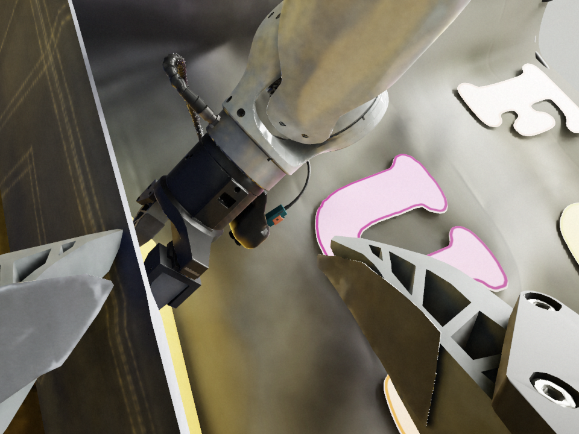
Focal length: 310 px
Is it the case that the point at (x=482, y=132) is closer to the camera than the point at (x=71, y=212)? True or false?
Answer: false
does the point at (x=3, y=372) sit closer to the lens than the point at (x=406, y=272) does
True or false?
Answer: true
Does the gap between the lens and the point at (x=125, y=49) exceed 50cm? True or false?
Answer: true
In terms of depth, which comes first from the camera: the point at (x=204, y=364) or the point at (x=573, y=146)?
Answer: the point at (x=204, y=364)
